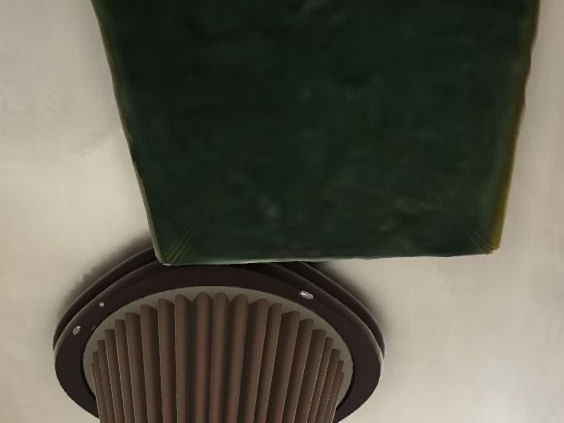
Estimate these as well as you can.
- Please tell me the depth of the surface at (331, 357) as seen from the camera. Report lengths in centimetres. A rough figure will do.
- It's roughly 24 cm from the lens.
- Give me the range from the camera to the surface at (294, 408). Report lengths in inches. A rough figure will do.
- 9 in or so.
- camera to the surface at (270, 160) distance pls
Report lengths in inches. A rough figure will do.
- It's roughly 7 in from the lens.
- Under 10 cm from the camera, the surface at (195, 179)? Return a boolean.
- false
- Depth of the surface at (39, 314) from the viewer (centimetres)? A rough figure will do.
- It's 25 cm away.
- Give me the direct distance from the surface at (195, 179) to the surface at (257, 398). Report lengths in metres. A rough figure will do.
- roughly 0.06 m
